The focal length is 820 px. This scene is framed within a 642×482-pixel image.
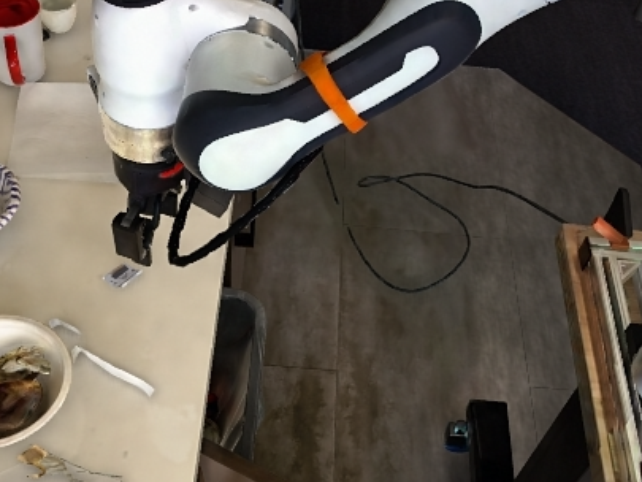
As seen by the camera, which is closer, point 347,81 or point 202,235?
point 347,81

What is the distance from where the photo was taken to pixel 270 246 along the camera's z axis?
2.164m

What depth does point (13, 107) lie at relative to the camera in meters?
1.163

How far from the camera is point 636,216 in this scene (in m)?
2.369

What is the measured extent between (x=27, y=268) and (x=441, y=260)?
4.520 ft

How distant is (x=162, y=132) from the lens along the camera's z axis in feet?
2.473

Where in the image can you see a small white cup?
(62, 0)

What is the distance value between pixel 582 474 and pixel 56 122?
35.35 inches

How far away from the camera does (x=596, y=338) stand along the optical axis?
3.786 feet

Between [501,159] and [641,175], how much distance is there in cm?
43.0

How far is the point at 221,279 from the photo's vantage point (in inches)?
39.90

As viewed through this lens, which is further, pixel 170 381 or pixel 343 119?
pixel 170 381

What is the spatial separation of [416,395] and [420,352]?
0.121 meters

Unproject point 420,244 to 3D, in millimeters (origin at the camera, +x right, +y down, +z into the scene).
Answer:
(270, 11, 2219)

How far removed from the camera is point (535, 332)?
2070 mm

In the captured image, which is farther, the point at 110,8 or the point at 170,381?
the point at 170,381

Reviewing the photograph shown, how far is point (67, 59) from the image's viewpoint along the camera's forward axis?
123.9cm

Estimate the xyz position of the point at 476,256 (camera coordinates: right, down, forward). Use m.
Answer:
(0.420, 0.041, 2.213)
